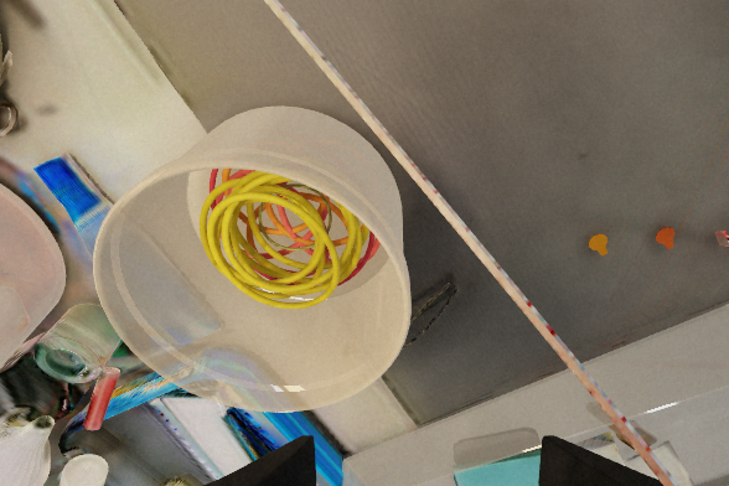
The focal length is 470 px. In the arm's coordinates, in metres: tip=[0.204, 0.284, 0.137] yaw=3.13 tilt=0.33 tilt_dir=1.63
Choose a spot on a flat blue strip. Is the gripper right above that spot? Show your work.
Flat blue strip: at (88, 212)
Where the gripper would land: (416, 298)
Error right in the image ≈ -0.096 m
Error up in the image ≈ 0.034 m
Image right, in the arm's axes = (cos(yaw), sin(yaw)) = (cos(3.13), sin(3.13)) = (-1.000, 0.012)
Image up, in the arm's axes = (-sin(yaw), cos(yaw)) = (-0.012, -1.000)
Move = error right · image right + error up · image up = -0.096 · (-1.000, 0.012) + 0.034 · (-0.012, -1.000) = (0.096, -0.035) m
New position = tip + move = (0.204, 0.284) + (0.096, -0.035) = (0.300, 0.249) m
Distance to move = √(0.096² + (-0.035)²) = 0.102 m
Lined up (within 0.02 m)? 0.102 ≥ 0.02, so no
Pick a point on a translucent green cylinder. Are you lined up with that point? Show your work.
Translucent green cylinder: at (65, 357)
Where the gripper would land: (416, 298)
Error right in the image ≈ -0.118 m
Error up in the image ≈ -0.014 m
Image right, in the arm's axes = (cos(yaw), sin(yaw)) = (cos(3.13), sin(3.13)) = (-1.000, 0.012)
Image up, in the arm's axes = (-sin(yaw), cos(yaw)) = (-0.012, -1.000)
Move = error right · image right + error up · image up = -0.118 · (-1.000, 0.012) + (-0.014) · (-0.012, -1.000) = (0.118, 0.013) m
New position = tip + move = (0.204, 0.284) + (0.118, 0.013) = (0.322, 0.297) m
Distance to move = √(0.118² + 0.013²) = 0.119 m
Lined up (within 0.02 m)? 0.119 ≥ 0.02, so no
